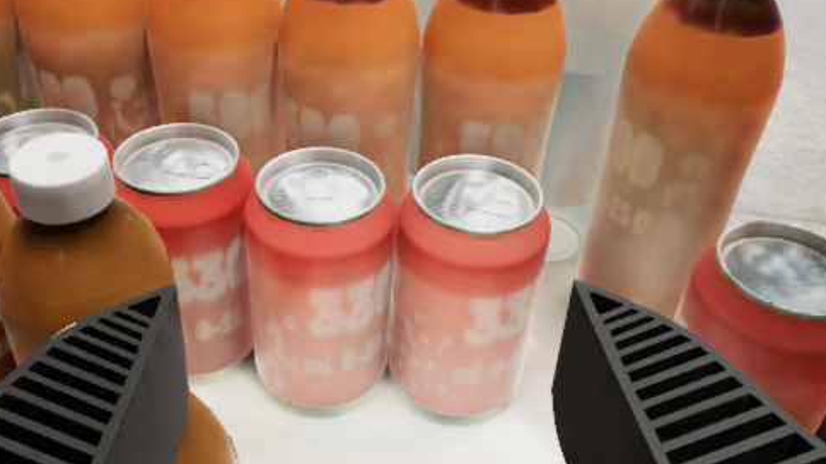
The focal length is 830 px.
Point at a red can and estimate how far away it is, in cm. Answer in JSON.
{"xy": [454, 362], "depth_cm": 36.2}
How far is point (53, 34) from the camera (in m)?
0.378
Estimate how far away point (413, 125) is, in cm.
45.6
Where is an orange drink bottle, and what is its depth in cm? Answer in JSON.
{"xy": [494, 104], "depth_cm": 35.7}
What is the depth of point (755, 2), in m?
0.328
